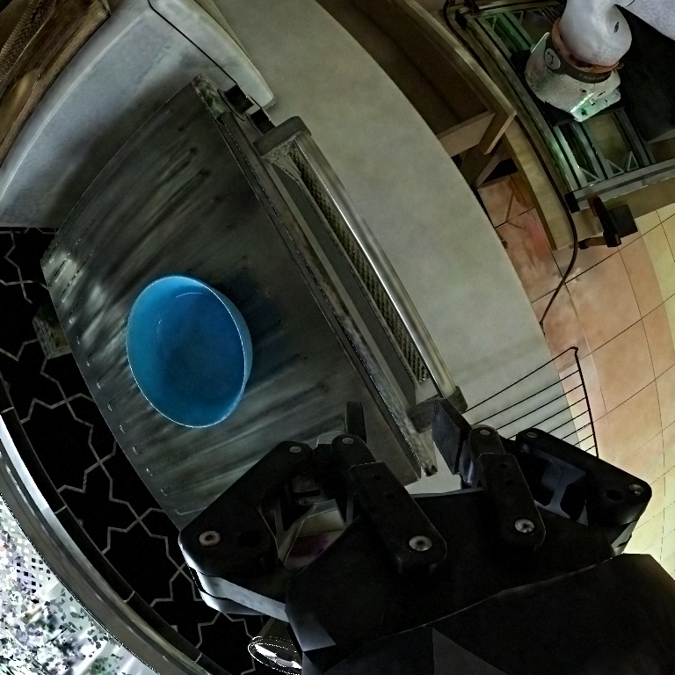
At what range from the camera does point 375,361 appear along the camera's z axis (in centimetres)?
24.0

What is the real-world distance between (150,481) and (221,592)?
0.335 metres

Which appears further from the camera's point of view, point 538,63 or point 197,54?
point 538,63

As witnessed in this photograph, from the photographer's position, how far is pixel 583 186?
0.471 meters

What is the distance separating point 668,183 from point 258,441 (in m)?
0.948

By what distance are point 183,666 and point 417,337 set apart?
635 mm

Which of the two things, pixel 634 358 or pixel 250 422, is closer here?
pixel 250 422

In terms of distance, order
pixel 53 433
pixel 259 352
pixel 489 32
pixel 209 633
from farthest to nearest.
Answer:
pixel 489 32 → pixel 209 633 → pixel 53 433 → pixel 259 352

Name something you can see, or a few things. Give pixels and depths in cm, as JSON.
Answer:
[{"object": "blue bowl", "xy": [172, 347], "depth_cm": 27.0}]

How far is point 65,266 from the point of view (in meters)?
0.292

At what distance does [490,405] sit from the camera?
0.479 m

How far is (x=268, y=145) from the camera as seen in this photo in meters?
0.232

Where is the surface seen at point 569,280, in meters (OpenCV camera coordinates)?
(1.023, -0.249, 1.213)

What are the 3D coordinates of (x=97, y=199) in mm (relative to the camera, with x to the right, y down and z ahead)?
(-252, -144, 267)

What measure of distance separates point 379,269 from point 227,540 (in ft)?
0.677

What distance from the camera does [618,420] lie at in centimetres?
125.8

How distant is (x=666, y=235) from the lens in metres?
1.035

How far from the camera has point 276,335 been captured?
25.1 centimetres
